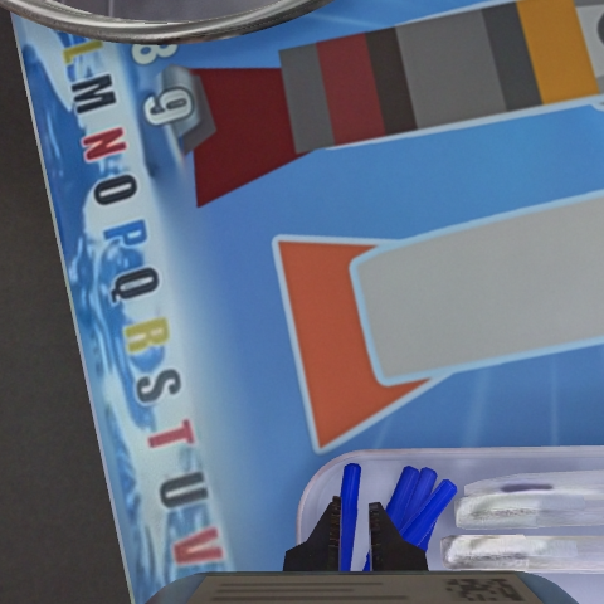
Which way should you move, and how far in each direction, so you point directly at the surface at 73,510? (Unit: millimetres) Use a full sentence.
To line the gripper up with the surface at 73,510, it should move 205 mm to the left and 140 mm down.
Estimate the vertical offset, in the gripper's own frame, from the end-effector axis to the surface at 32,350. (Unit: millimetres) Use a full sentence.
The gripper's vertical error to the surface at 32,350, expressed in its own frame, is 31 mm down.
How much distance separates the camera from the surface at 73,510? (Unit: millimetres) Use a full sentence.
From the viewpoint of this photo, the surface at 73,510 is 420 mm away.
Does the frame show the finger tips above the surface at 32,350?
No.
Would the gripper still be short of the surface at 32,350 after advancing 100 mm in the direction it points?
yes
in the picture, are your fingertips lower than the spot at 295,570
No.
